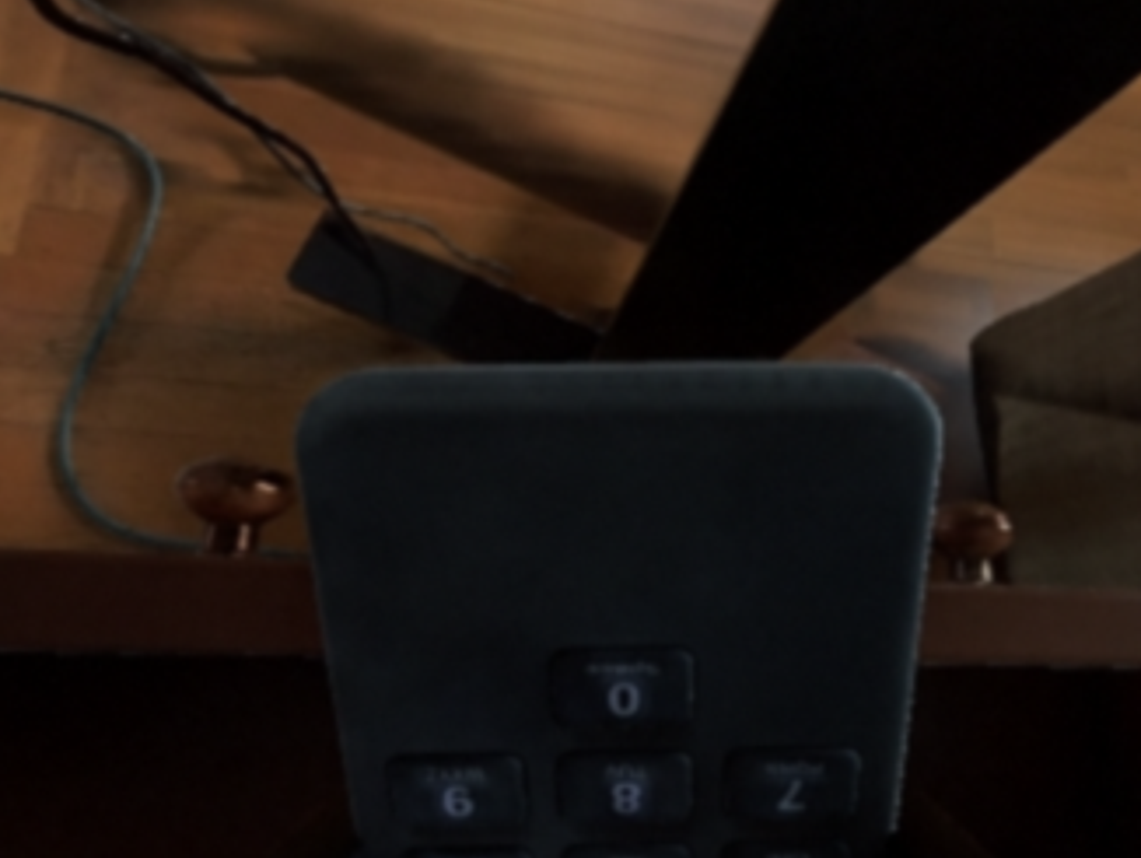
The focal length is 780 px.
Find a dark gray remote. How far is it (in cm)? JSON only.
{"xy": [554, 800], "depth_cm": 6.2}
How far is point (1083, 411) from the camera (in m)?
0.712
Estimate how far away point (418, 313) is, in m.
0.670
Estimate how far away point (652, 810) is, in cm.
6.2
